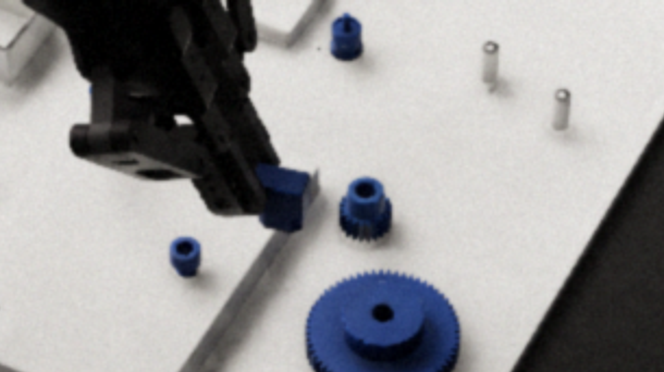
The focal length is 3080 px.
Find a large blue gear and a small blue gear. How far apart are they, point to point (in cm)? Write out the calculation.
Large blue gear: pixel (369, 353), depth ≈ 122.1 cm
Small blue gear: pixel (364, 214), depth ≈ 126.4 cm
Gap across the image ≈ 5.8 cm
Depth gap = 126.4 - 122.1 = 4.3 cm
Total distance = √(gap across the image² + depth gap²) = √(5.8² + 4.3²) = 7.2 cm
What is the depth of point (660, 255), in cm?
128.6
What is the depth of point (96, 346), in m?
1.22
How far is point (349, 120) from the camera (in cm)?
131.4
